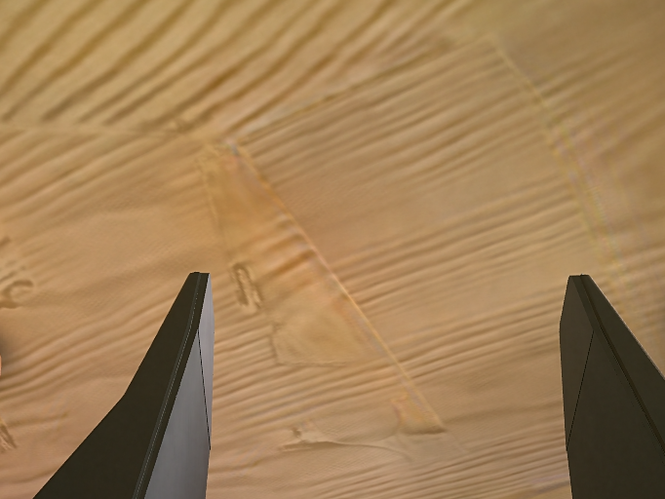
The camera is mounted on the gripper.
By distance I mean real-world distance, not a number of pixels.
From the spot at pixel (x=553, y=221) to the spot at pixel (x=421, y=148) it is 4.9 cm.
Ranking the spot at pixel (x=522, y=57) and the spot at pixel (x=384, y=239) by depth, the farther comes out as the spot at pixel (x=384, y=239).
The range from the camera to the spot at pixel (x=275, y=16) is 20.2 cm.
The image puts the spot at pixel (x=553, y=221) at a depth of 24.2 cm.
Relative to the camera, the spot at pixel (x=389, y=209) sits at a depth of 24.2 cm.
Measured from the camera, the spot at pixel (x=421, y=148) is 22.7 cm away.
